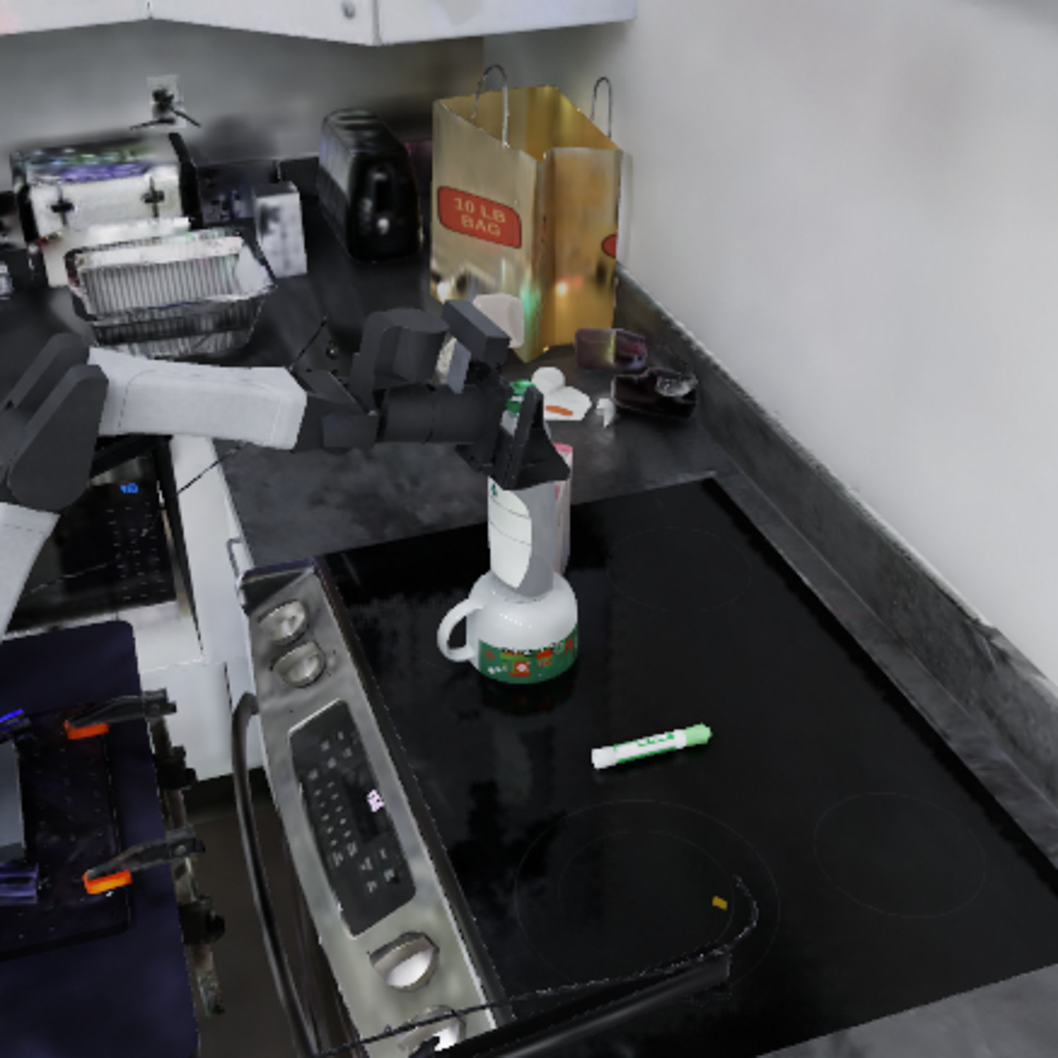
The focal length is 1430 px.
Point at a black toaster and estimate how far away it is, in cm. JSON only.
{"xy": [370, 201], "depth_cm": 237.1}
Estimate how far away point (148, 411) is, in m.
1.183
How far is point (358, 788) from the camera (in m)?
1.413
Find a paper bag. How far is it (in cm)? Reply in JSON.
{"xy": [513, 155], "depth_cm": 199.7}
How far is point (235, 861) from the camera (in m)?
2.545
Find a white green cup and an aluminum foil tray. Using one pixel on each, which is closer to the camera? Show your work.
White green cup: at (503, 653), depth ≈ 148.6 cm
Aluminum foil tray: at (213, 286), depth ≈ 232.6 cm
Compare the depths: 148.6 < 232.6
Closer to the camera: white green cup
